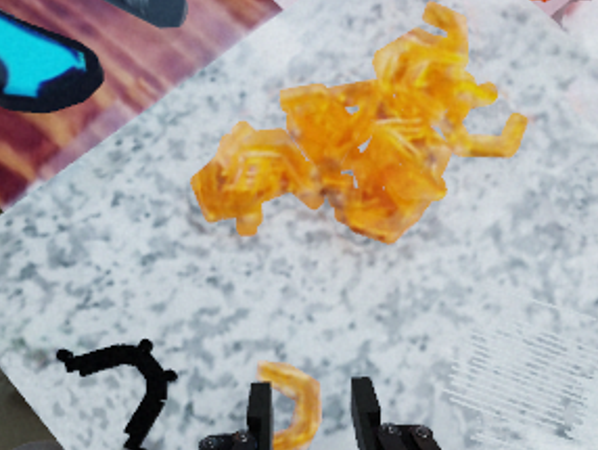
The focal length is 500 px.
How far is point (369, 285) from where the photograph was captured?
21.6cm

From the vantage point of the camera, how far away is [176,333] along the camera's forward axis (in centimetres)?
20.2

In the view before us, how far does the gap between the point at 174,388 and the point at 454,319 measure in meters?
0.12

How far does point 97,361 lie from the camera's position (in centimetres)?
19.1

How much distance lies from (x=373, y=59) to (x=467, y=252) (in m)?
0.10

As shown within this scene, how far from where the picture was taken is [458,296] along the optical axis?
0.711 feet

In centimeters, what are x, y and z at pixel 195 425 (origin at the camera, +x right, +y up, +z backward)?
(-4.2, -8.2, -18.7)

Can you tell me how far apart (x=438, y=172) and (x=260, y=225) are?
0.08 metres

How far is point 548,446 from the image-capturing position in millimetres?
185

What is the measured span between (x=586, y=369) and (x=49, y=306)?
229mm

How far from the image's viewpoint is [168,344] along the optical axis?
0.657 feet

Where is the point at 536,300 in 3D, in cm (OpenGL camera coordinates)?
(10.4, -3.6, -21.7)

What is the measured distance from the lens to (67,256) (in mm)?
214

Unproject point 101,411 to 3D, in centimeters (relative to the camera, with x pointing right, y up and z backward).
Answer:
(-7.9, -7.5, -18.7)

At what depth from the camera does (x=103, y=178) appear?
9.05 inches

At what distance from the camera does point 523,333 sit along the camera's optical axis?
0.693ft
